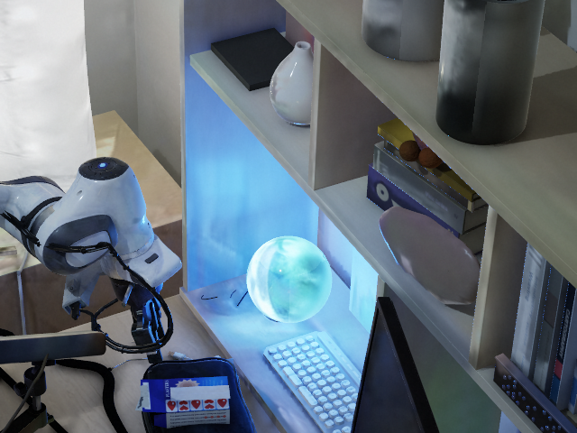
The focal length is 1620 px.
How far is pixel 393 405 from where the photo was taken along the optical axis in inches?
79.52

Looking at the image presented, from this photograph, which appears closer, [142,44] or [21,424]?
[21,424]

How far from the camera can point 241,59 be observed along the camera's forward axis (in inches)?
97.40

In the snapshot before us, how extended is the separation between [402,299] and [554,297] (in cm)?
30.1

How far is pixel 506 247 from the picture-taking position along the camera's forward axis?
184.2 cm

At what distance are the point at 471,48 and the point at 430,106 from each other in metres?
0.15

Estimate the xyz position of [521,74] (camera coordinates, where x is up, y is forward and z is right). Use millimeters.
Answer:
(157, 1796, 258)

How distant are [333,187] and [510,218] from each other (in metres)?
0.52

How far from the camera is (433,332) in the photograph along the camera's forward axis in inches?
79.37

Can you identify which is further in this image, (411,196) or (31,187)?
(31,187)

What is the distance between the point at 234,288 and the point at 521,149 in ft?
3.42

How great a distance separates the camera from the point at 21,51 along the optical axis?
2.71m

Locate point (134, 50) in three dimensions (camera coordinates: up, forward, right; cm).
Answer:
(36.5, 356.5, -33.7)

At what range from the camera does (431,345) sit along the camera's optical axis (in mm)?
2217

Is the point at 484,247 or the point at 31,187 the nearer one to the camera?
the point at 484,247

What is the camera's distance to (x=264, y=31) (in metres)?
2.54

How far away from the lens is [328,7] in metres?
2.09
